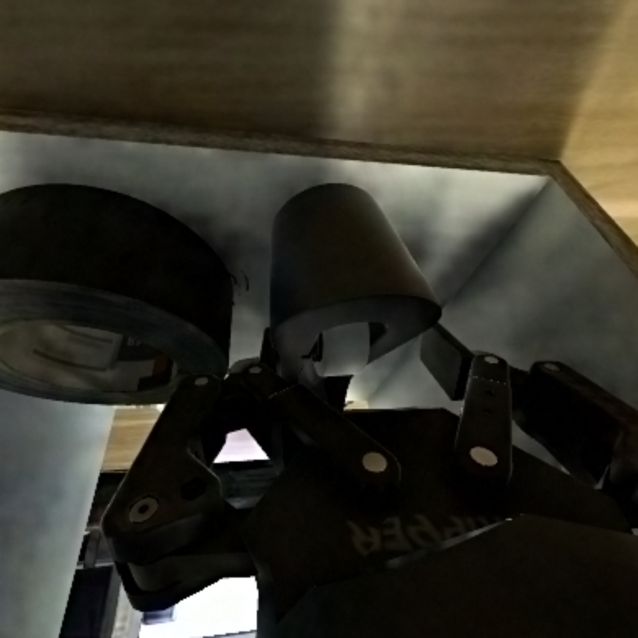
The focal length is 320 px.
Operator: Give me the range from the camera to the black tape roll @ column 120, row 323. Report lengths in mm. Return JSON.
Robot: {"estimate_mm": 120}
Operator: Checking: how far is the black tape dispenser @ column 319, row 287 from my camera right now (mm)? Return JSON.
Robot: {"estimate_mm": 96}
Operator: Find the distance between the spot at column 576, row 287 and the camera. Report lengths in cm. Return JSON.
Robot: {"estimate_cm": 13.9}
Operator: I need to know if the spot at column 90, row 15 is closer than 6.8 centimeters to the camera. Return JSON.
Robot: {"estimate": false}
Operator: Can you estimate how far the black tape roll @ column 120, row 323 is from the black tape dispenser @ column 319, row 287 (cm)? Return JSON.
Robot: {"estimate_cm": 8.3}
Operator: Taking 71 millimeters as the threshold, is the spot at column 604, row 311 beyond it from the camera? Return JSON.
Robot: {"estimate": true}
